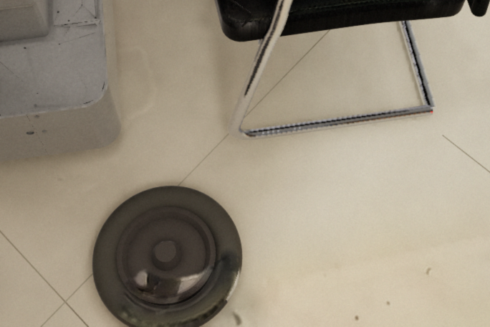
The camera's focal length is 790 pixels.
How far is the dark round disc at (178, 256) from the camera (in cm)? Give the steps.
True size ~ 28.8 cm
Edges: (92, 256), (241, 256)
Size in the image = 241 - 92 = 149 px
Distance from the camera = focal length * true size / size in the image = 790 * 28.8 / 149 = 152.7 cm
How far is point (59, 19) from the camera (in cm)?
157.1
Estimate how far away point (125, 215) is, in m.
1.57
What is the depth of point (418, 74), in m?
1.78
